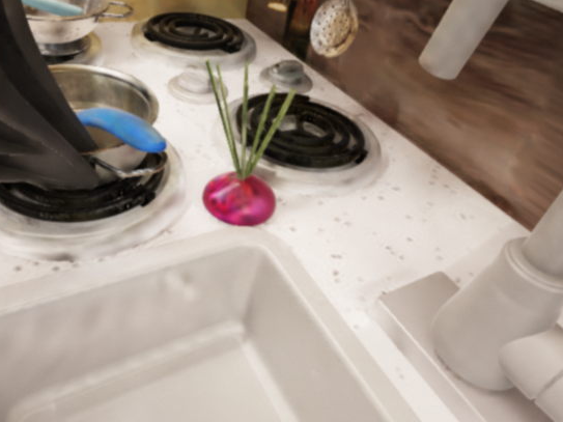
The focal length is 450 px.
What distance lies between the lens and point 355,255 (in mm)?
275

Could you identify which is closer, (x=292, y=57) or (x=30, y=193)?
(x=30, y=193)

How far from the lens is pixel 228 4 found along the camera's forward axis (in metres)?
0.553

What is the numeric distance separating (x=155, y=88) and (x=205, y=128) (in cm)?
7.5

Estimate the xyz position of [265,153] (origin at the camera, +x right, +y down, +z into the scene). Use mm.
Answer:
(-11, -41, 317)

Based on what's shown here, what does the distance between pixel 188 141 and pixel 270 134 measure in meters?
0.088

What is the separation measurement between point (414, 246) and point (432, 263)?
0.63 inches

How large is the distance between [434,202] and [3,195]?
27.9 centimetres

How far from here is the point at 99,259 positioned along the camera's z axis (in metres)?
0.234

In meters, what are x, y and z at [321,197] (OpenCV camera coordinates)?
(0.028, -0.010, 0.312)

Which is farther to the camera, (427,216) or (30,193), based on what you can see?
(427,216)

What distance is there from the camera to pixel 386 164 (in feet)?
1.186

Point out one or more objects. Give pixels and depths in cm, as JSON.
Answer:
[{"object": "blue handled utensil", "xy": [102, 117], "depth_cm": 23.5}, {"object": "skimmer ladle", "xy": [343, 0], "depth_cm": 35.1}, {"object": "purple onion", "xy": [232, 201], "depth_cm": 26.9}, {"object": "stove knob", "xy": [292, 73], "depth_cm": 43.8}]

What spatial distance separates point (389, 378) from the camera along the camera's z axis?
216 millimetres

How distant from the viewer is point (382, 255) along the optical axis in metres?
0.279

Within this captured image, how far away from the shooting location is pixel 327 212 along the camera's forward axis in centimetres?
30.1

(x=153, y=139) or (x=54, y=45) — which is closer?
(x=153, y=139)

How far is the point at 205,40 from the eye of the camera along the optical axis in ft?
1.468
